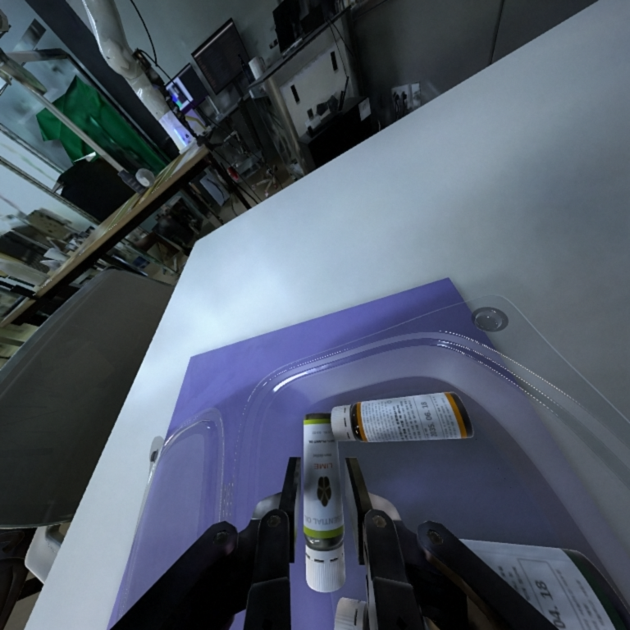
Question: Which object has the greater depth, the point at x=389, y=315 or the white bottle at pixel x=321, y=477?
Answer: The point at x=389, y=315.

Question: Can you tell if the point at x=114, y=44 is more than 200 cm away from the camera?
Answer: No.

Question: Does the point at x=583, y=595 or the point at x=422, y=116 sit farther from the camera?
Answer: The point at x=422, y=116.

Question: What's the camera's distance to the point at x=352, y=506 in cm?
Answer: 9.5 cm.

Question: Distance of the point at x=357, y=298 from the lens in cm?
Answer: 19.8 cm.

